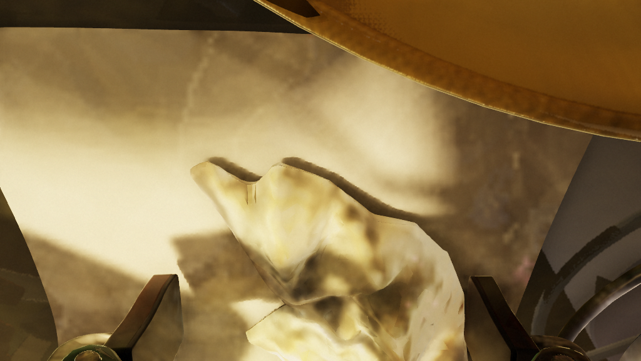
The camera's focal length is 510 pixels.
(1) Pick the nearer of point (119, 280) and point (476, 336).
A: point (476, 336)
B: point (119, 280)
Solution: A
(2) Pick the nearer of the crumpled tissue at (392, 304) and point (65, 303).
A: point (65, 303)
B: the crumpled tissue at (392, 304)
Solution: B
(3) Pick the nearer of point (188, 341) and point (422, 284).
A: point (188, 341)
B: point (422, 284)
Solution: B
(4) The crumpled tissue at (392, 304) from point (188, 341), distance?
A: 2 in
B: 1 in
C: 3 in
Solution: C
(5) Determine the distance from point (422, 284) to point (119, 280).
A: 4 in
B: 2 in
Solution: A
(6) Guess how far point (296, 75) is from the lens.
A: 9 in
B: 4 in
Solution: B
